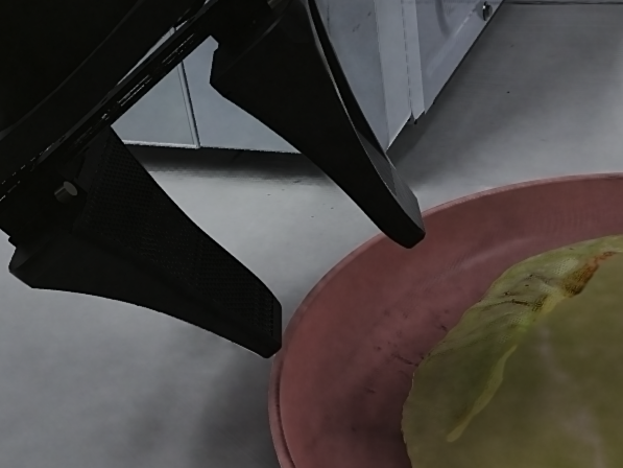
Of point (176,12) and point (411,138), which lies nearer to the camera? point (176,12)
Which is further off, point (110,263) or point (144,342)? point (144,342)
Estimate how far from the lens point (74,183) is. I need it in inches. 9.6
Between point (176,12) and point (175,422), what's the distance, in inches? 6.6
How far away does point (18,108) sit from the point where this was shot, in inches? 8.5
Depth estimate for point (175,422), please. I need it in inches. 13.2
